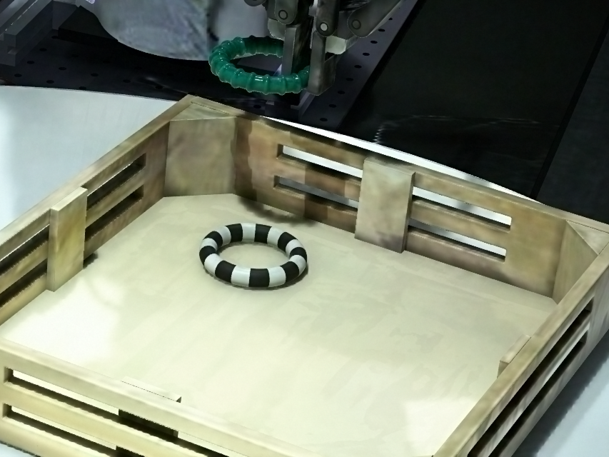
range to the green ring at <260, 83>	123 cm
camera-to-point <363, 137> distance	166 cm
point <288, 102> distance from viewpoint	163 cm
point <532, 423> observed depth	115 cm
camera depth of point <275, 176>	132 cm
